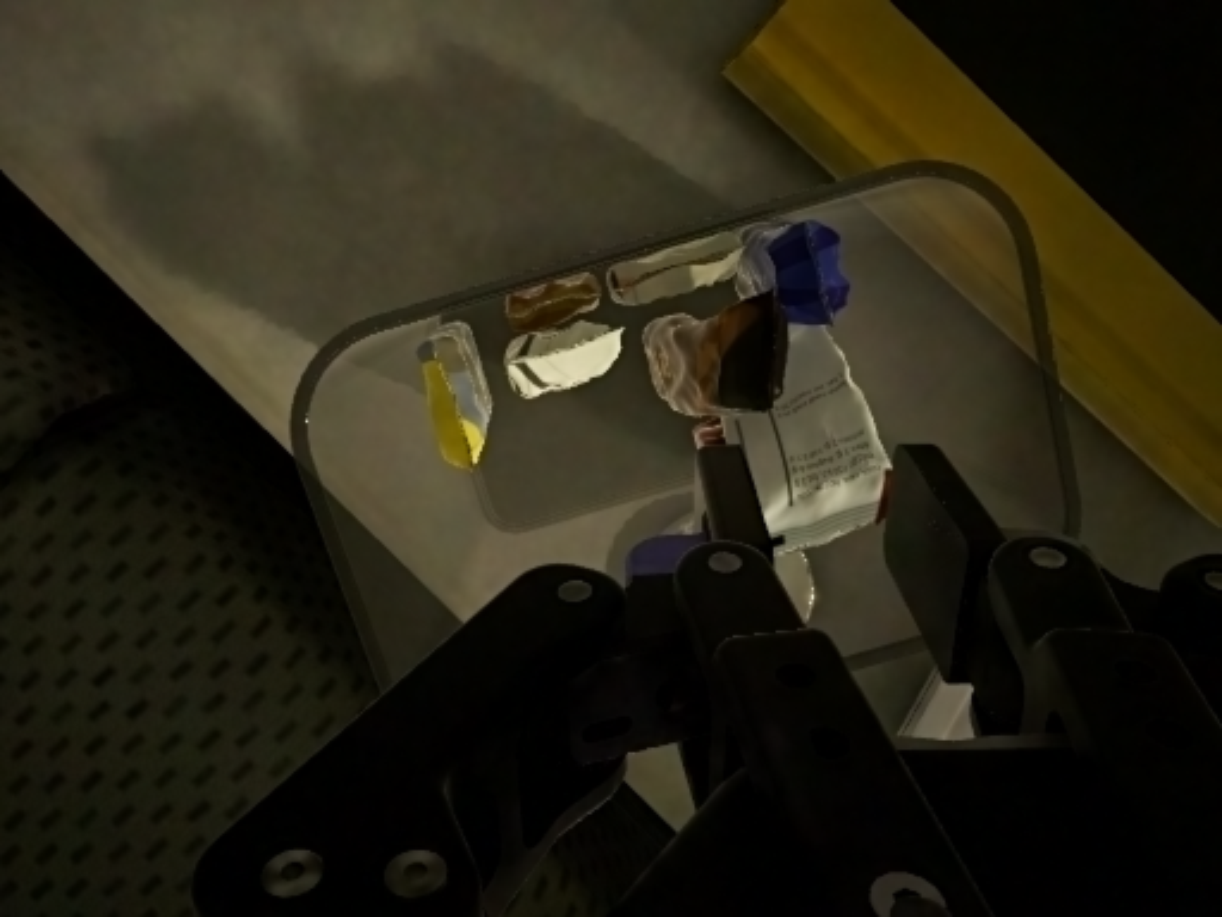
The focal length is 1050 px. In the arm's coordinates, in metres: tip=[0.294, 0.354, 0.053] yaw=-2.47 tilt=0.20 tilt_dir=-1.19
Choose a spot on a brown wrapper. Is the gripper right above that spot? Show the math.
Brown wrapper: at (717, 349)
Where the gripper would land: (706, 379)
Offset right in the image ~ 0.002 m
Offset up in the image ~ 0.009 m
Image right, in the arm's axes = (cos(yaw), sin(yaw)) = (cos(-2.47), sin(-2.47)) = (-0.783, -0.622)
Image up, in the arm's axes = (-sin(yaw), cos(yaw)) = (0.622, -0.783)
Move = offset right * image right + offset up * image up = 0.002 * (-0.783, -0.622) + 0.009 * (0.622, -0.783) = (0.004, -0.008) m
New position = tip + move = (0.294, 0.354) + (0.004, -0.008) = (0.298, 0.346) m
Distance to move = sqrt(0.004**2 + (-0.008)**2) = 0.009 m
Lined up (within 0.02 m)? 0.009 < 0.02, so yes
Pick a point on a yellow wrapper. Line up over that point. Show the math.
Yellow wrapper: at (457, 366)
Where the gripper would land: (706, 379)
Offset right in the image ~ -0.067 m
Offset up in the image ~ 0.004 m
Image right, in the arm's axes = (cos(yaw), sin(yaw)) = (cos(-2.47), sin(-2.47)) = (-0.783, -0.622)
Image up, in the arm's axes = (-sin(yaw), cos(yaw)) = (0.622, -0.783)
Move = offset right * image right + offset up * image up = -0.067 * (-0.783, -0.622) + 0.004 * (0.622, -0.783) = (0.055, 0.039) m
New position = tip + move = (0.294, 0.354) + (0.055, 0.039) = (0.349, 0.393) m
Distance to move = sqrt(0.055**2 + 0.039**2) = 0.067 m
Lined up before the move (within 0.02 m)? 0.067 >= 0.02, so no
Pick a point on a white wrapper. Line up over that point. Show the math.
White wrapper: at (542, 368)
Where the gripper would land: (706, 379)
Offset right in the image ~ -0.044 m
Offset up in the image ~ 0.004 m
Image right, in the arm's axes = (cos(yaw), sin(yaw)) = (cos(-2.47), sin(-2.47)) = (-0.783, -0.622)
Image up, in the arm's axes = (-sin(yaw), cos(yaw)) = (0.622, -0.783)
Move = offset right * image right + offset up * image up = -0.044 * (-0.783, -0.622) + 0.004 * (0.622, -0.783) = (0.037, 0.024) m
New position = tip + move = (0.294, 0.354) + (0.037, 0.024) = (0.331, 0.378) m
Distance to move = sqrt(0.037**2 + 0.024**2) = 0.044 m
Lined up before the move (within 0.02 m)? 0.044 >= 0.02, so no
